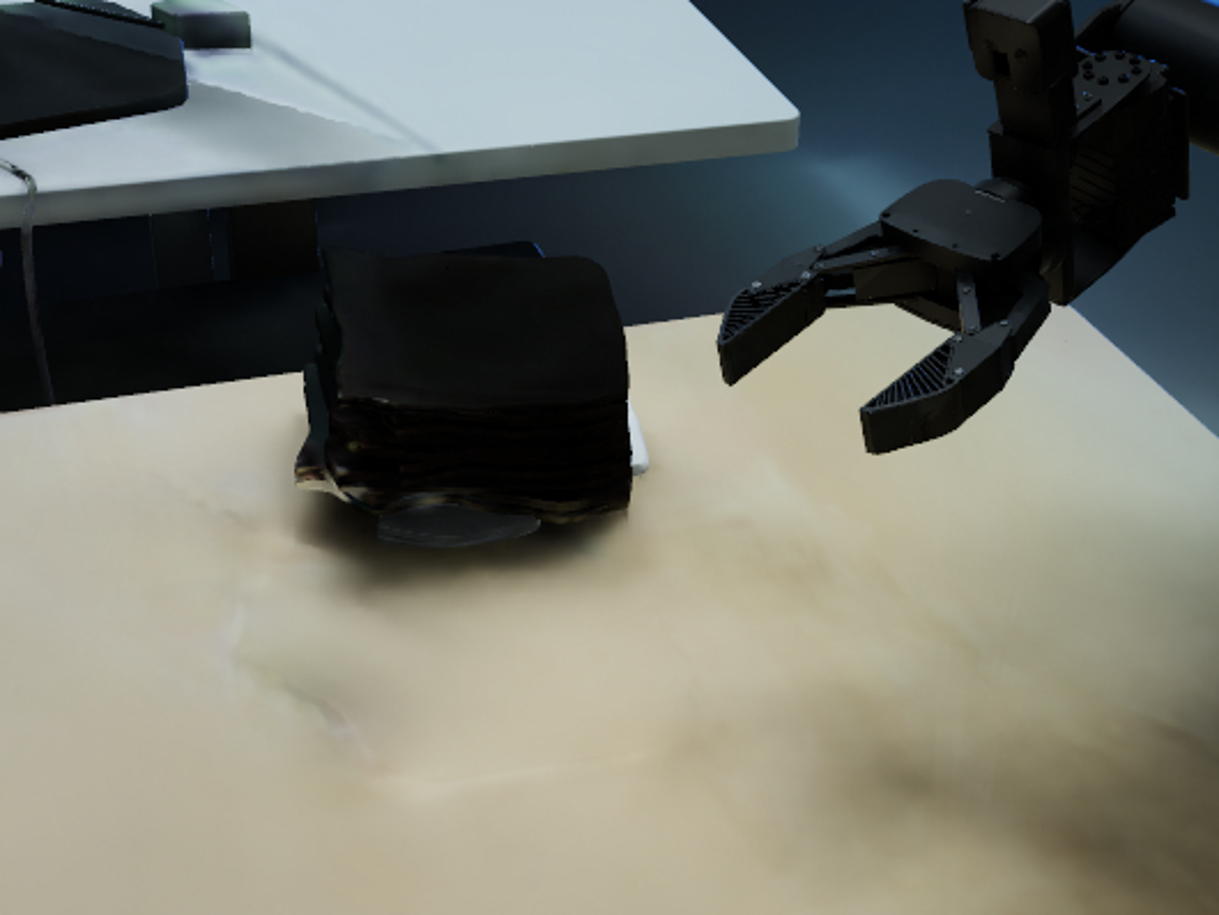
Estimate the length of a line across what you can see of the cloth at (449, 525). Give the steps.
Actual size ≈ 9.7 cm
Edges: (377, 525), (540, 525)
Size in pixels = 540 - 377 = 163 px
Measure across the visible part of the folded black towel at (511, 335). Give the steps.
Actual size ≈ 17.0 cm
Edges: (338, 330), (625, 339)
Size in pixels = sqrt((625 - 338)^2 + (339 - 330)^2) = 287 px
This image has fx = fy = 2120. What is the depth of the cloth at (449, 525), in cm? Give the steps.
Depth = focal length * actual size / size in pixels = 2120 * 9.7 / 163 = 126.2 cm
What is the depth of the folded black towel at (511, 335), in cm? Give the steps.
Depth = focal length * actual size / size in pixels = 2120 * 17.0 / 287 = 125.6 cm
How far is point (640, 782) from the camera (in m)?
1.06
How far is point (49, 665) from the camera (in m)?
1.15
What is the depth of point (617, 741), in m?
1.09
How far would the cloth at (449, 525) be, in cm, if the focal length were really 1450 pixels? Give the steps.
Depth = focal length * actual size / size in pixels = 1450 * 9.7 / 163 = 86.3 cm
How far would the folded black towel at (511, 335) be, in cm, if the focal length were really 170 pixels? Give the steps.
Depth = focal length * actual size / size in pixels = 170 * 17.0 / 287 = 10.1 cm
